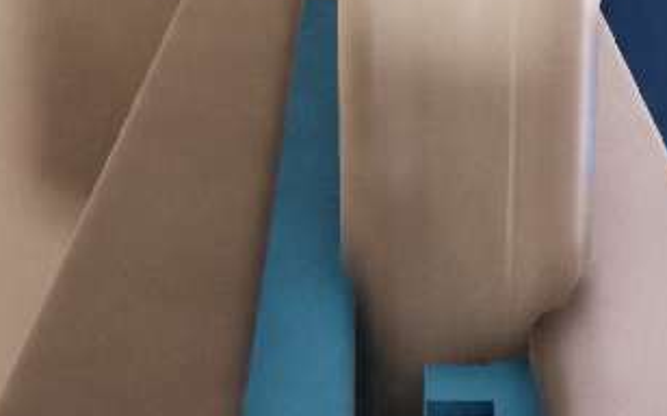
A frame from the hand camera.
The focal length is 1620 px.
farther object (the surface at (42, 157) | the surface at (234, 24))	the surface at (42, 157)
farther object (the surface at (144, 5) | the surface at (611, 406))	the surface at (144, 5)
farther object (the surface at (102, 46) | the surface at (167, 154))	the surface at (102, 46)
